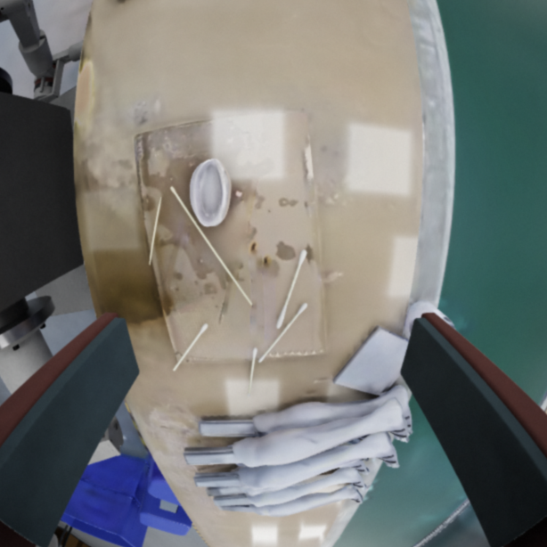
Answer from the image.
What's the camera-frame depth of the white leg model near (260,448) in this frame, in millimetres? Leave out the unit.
215

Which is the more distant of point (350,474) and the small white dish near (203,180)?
point (350,474)

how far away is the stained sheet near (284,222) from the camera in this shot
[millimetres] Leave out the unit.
203

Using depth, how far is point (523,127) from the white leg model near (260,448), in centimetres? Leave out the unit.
42.9

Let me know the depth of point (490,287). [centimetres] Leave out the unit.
23.6

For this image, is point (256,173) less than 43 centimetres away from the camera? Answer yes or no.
yes

